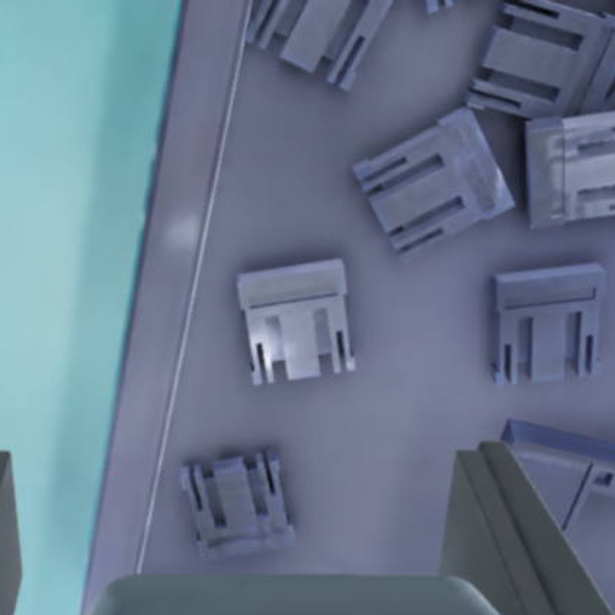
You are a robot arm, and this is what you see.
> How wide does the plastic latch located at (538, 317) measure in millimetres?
18 mm
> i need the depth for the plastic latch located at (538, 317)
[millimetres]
175 mm
